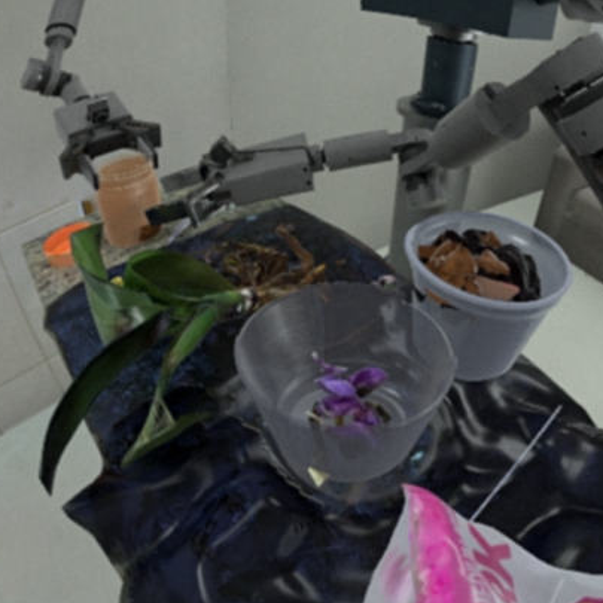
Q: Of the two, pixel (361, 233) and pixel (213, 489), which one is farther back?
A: Pixel (361, 233).
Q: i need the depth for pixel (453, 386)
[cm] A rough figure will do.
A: 42 cm.
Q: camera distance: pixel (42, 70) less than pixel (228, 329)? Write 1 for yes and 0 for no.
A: 0
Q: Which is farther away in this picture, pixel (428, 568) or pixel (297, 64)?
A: Pixel (297, 64).
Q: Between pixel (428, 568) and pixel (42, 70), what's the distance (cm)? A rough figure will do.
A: 86 cm.
